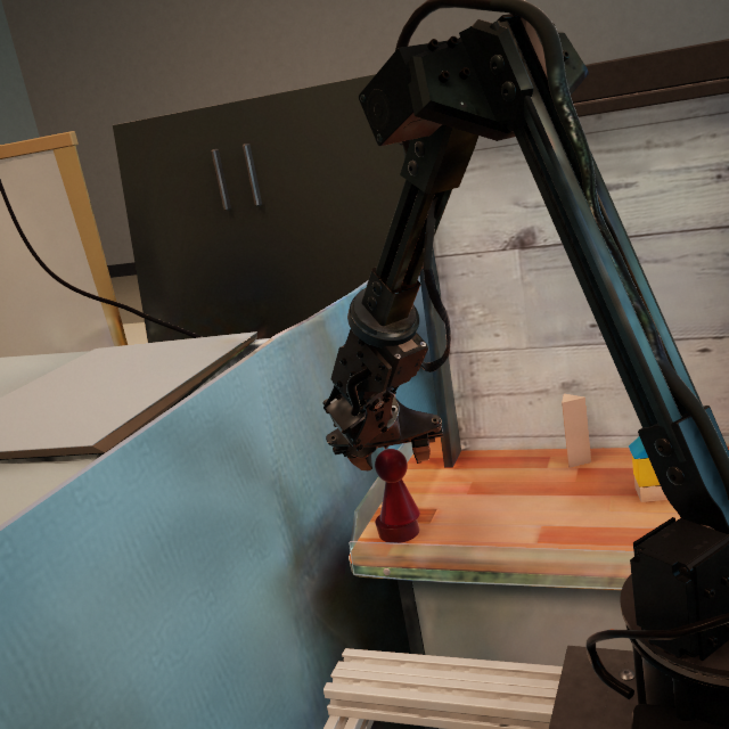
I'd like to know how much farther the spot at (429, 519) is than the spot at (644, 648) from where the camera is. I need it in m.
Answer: 0.423 m
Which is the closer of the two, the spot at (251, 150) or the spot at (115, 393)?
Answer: the spot at (115, 393)
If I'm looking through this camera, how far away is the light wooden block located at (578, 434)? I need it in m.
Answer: 0.843 m
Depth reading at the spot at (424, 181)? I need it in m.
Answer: 0.451 m
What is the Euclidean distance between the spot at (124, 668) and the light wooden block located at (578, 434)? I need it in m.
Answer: 0.496 m
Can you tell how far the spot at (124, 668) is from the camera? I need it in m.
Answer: 0.588 m
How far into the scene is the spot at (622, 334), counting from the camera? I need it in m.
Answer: 0.367 m
